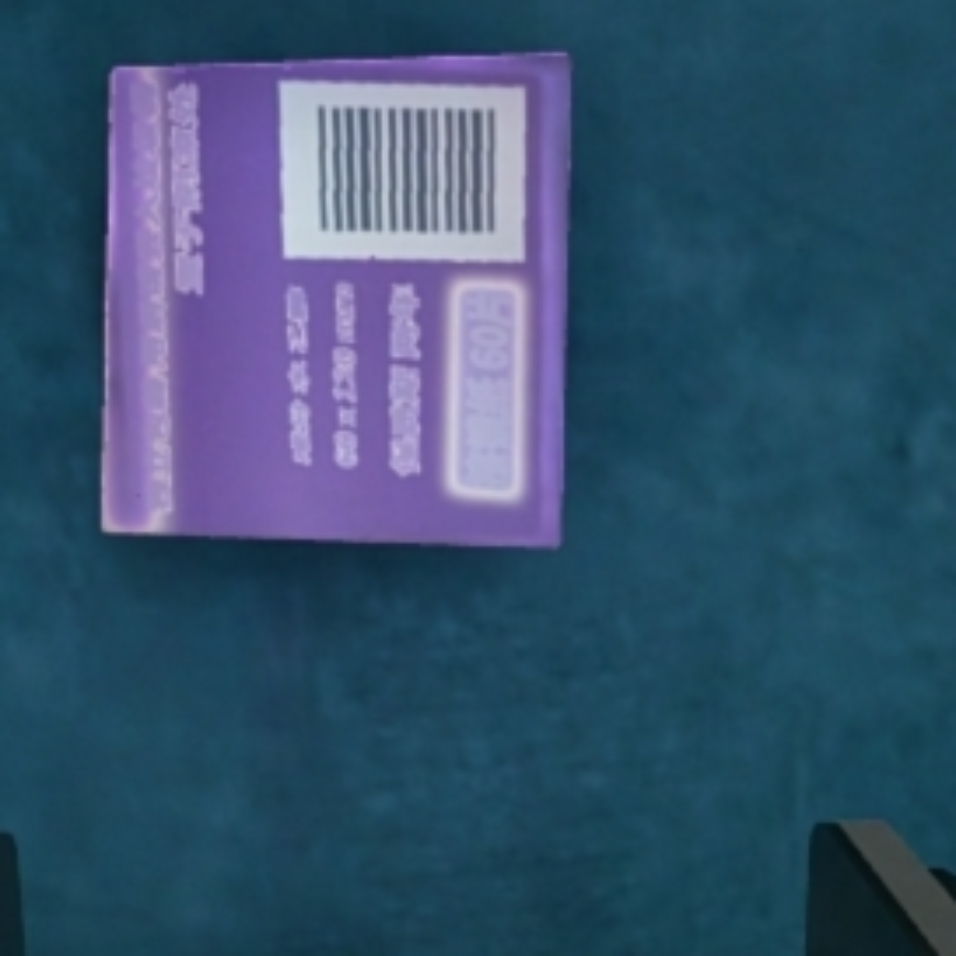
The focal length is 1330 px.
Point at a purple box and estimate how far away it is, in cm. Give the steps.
Position in the image: (288, 260)
Endpoints: (331, 538), (341, 59)
Size in pixels = √((341 − 331)² + (538 − 59)²) = 479 px
Physical size ≈ 6.6 cm
Distance from the camera = focal length × physical size ÷ size in pixels = 1330 × 6.6 ÷ 479 = 18.3 cm
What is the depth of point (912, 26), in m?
0.22
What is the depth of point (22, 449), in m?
0.24
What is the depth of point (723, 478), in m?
0.24
